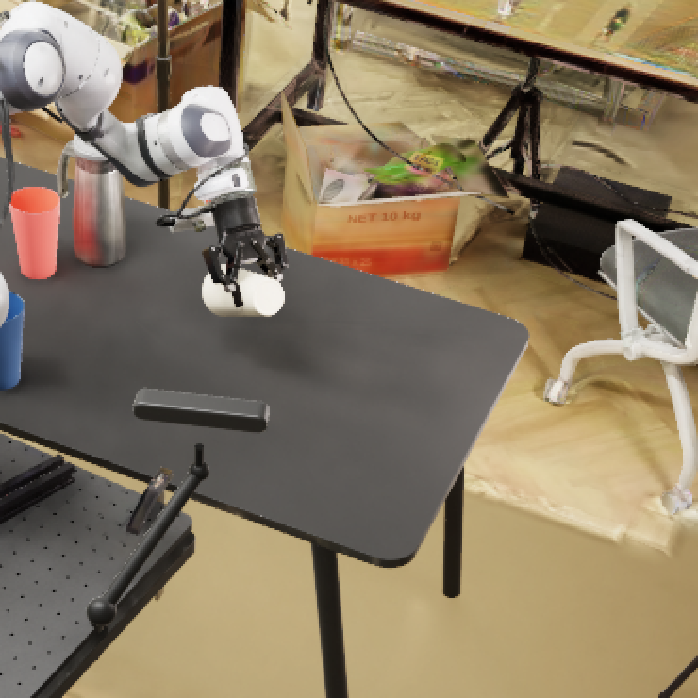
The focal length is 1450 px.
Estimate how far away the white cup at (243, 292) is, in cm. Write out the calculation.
Real span: about 7.6 cm
Opposite edges: (243, 270), (243, 316)
Span in pixels = 316 - 270 = 46 px
Distance = focal length * real span / span in pixels = 1450 * 7.6 / 46 = 239.6 cm
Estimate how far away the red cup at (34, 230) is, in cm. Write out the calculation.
Real span: about 16.1 cm
Opposite edges: (34, 187), (34, 278)
Span in pixels = 278 - 187 = 91 px
Distance = focal length * real span / span in pixels = 1450 * 16.1 / 91 = 256.5 cm
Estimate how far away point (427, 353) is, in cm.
256.8
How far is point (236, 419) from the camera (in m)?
1.86
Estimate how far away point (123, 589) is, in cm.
192.2
